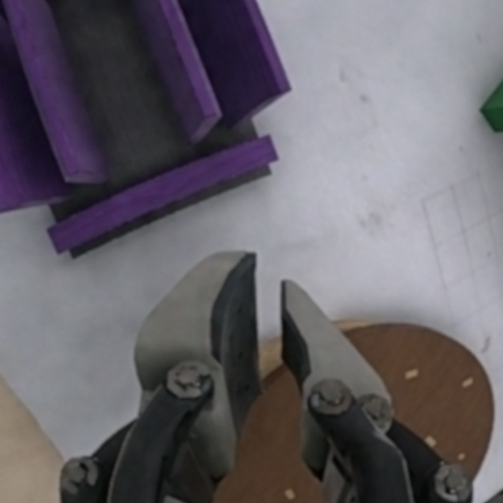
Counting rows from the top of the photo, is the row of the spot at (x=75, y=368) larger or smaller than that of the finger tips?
larger
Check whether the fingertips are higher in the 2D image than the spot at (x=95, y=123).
no
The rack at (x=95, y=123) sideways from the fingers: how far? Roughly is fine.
3 inches to the left
